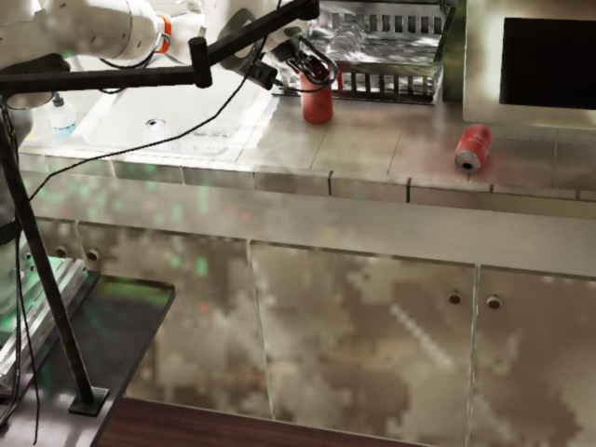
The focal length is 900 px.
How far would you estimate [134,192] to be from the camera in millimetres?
1957

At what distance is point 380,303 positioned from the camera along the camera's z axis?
1.968 metres

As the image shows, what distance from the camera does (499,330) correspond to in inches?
75.78

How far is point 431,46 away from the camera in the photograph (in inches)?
84.20

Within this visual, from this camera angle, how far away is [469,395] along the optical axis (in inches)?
82.77

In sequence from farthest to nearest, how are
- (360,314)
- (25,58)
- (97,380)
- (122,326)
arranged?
(360,314)
(122,326)
(97,380)
(25,58)

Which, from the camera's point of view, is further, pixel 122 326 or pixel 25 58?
pixel 122 326

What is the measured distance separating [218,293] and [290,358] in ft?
0.789

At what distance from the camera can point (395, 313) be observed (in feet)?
6.480

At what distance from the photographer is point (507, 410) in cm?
207.2

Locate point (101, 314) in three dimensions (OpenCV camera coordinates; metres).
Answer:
(-0.398, 0.183, 1.826)

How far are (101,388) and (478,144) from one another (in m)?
0.835

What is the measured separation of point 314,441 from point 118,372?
0.851m

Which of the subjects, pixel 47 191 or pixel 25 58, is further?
pixel 47 191

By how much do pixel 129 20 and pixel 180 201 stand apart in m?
0.589

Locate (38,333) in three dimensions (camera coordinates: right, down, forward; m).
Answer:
(-0.497, 0.211, 1.732)

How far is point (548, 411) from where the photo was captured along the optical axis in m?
2.039

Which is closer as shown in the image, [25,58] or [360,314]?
[25,58]

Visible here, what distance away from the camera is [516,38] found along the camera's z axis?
1716mm

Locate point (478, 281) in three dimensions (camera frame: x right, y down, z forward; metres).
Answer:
(0.375, 0.121, 1.882)

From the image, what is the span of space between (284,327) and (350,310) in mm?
180

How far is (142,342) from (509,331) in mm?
771

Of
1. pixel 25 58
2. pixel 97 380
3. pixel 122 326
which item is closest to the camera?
pixel 25 58
